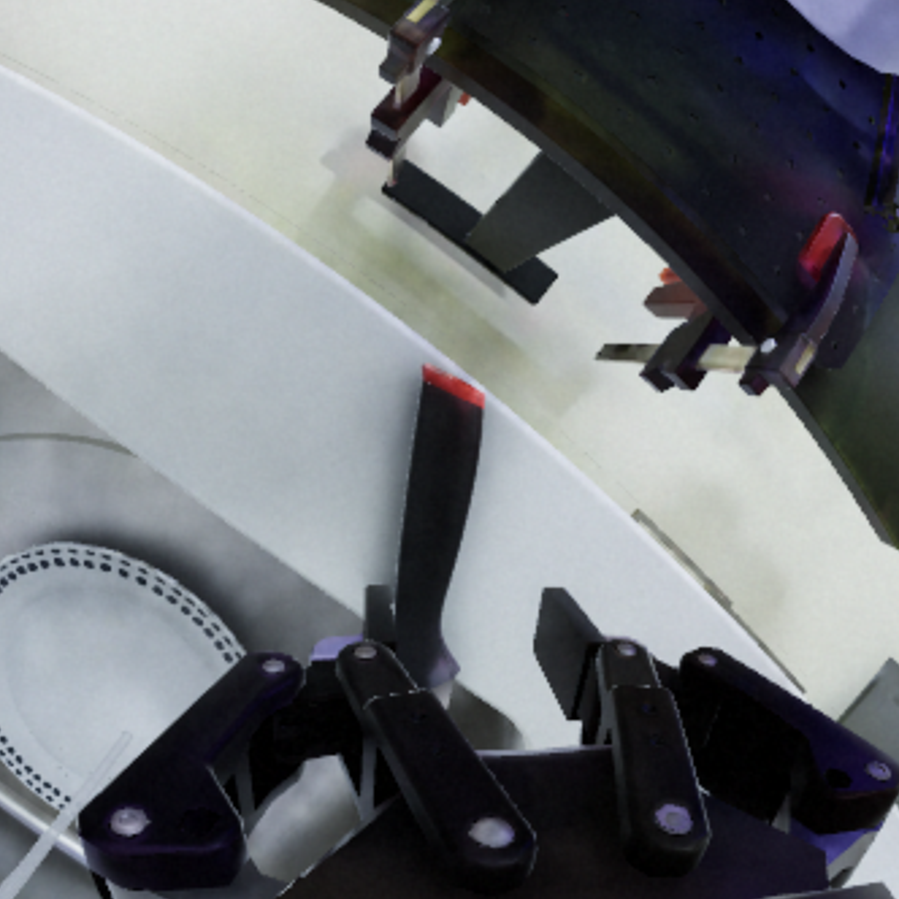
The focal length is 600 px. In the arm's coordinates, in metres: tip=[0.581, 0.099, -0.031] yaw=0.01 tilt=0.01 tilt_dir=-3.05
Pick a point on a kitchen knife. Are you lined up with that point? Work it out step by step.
Kitchen knife: pixel (437, 502)
Where the gripper would land: (445, 554)
Gap right in the picture ≈ -0.005 m
Gap up in the picture ≈ 0.019 m
Picture right, in the arm's axes = (cos(yaw), sin(yaw)) = (cos(0.01), sin(0.01)) = (1.000, 0.010)
Picture up, in the arm's axes = (-sin(yaw), cos(yaw)) = (-0.010, 1.000)
Move = gap right · picture right + gap up · picture up = -0.005 · (1.000, 0.010) + 0.019 · (-0.010, 1.000) = (-0.005, 0.019) m
New position = tip + move = (0.581, 0.099) + (-0.005, 0.019) = (0.576, 0.118) m
Length of the move = √((-0.005)² + 0.019²) = 0.01965 m
Lined up (within 0.02 m)? 0.01965 < 0.02, so yes
